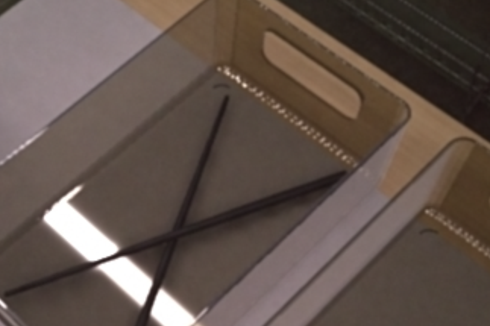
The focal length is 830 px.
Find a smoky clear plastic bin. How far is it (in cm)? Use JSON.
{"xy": [40, 197], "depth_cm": 54.1}
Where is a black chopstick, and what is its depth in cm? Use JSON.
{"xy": [255, 208], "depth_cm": 54.0}
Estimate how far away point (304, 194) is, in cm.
54.8
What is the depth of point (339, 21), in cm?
143.2
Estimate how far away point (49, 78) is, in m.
0.611
